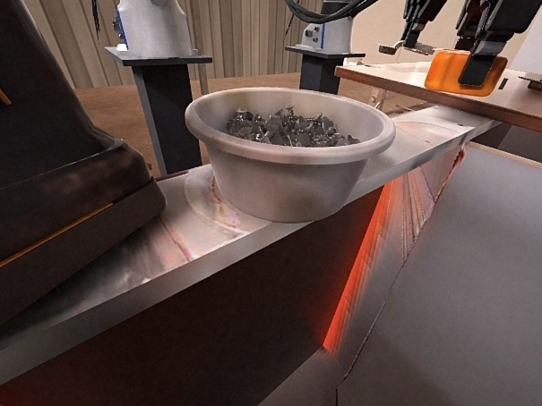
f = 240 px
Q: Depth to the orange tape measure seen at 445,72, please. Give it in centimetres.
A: 25.4cm
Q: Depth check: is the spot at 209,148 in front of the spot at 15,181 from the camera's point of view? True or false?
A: false
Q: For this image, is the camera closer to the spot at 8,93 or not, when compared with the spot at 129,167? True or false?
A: true
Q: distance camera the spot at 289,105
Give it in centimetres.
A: 18.0cm
